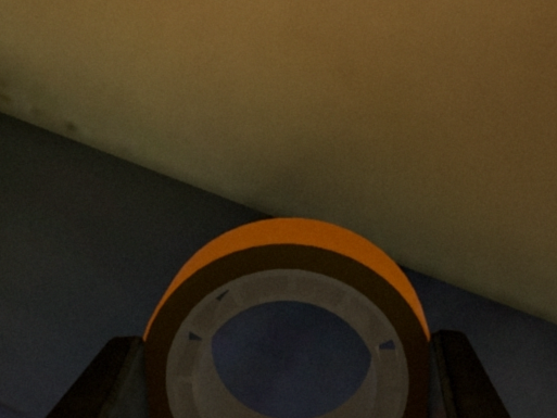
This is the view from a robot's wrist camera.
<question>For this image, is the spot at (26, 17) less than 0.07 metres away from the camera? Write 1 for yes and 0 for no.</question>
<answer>0</answer>
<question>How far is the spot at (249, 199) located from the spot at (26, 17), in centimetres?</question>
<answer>4.6 centimetres or so.</answer>
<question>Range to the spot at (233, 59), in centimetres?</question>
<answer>I'd say 12.5 centimetres.</answer>
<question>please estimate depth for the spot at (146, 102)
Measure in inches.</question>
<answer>The spot at (146, 102) sits about 5.1 inches away.</answer>
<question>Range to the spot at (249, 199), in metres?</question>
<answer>Close to 0.133 metres.</answer>
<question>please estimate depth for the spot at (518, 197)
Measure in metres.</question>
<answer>It's about 0.129 metres away.</answer>
